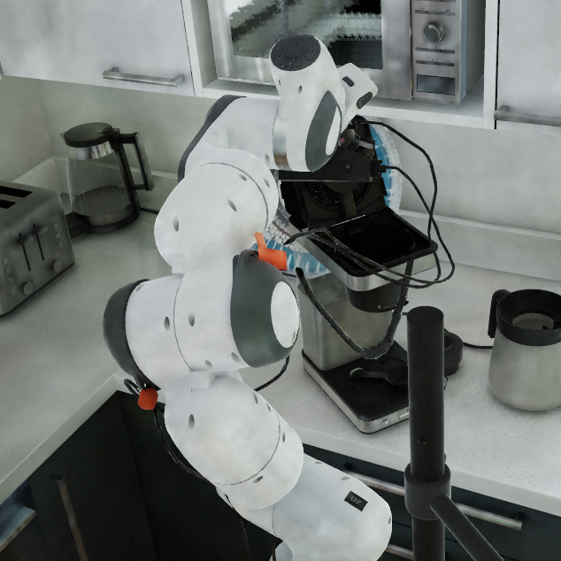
For the microwave button near 446,83 versus the glass kettle jug near 114,187, closer to the camera is the microwave button.
From the viewpoint of this photo, the black measuring spoon near 391,376 is 1.8 meters away.
The silver microwave oven near 440,64 and the spot at pixel 207,376 differ in depth, and the closer of them is the spot at pixel 207,376.
Along the depth axis, the spot at pixel 53,246 lies beyond the spot at pixel 555,480 by 0.7 meters.
The segment joining the glass kettle jug near 114,187 and the microwave button near 446,83 has a length of 1.1 meters.
In terms of distance to the camera, between the spot at pixel 213,36 and the spot at pixel 103,119 the larger belongs to the spot at pixel 103,119.
